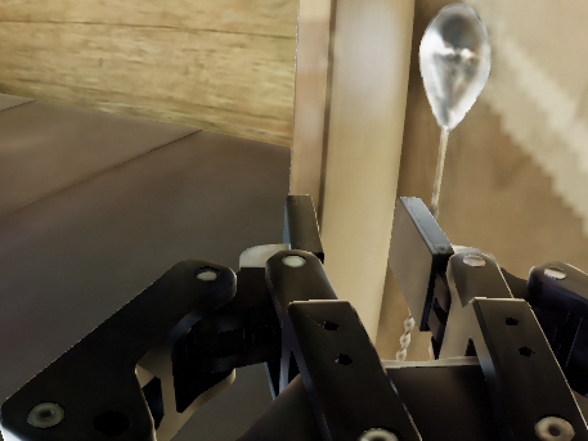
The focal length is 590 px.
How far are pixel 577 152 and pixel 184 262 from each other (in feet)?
0.556

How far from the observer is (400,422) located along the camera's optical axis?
0.247 feet

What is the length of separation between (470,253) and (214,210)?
528mm

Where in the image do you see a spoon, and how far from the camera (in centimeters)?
(452,61), 22.4 centimeters

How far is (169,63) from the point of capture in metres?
1.032

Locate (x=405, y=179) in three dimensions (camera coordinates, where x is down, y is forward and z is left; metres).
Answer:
(-0.018, 0.256, -0.049)

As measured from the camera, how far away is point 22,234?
0.562 meters

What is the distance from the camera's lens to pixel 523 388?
0.083 m

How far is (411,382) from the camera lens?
9.4cm

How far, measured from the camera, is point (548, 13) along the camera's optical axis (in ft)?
0.665

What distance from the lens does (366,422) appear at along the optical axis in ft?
0.247

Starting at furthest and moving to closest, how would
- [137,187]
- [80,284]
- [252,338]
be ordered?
[137,187] > [80,284] > [252,338]

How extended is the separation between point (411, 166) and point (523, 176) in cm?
4.9

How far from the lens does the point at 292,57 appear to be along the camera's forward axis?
91.9 centimetres

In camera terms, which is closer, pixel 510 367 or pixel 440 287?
pixel 510 367

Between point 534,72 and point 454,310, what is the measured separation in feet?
0.447

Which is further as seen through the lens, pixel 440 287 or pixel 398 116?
pixel 398 116

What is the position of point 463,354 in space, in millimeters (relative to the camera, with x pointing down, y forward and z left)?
(25, 108, -32)
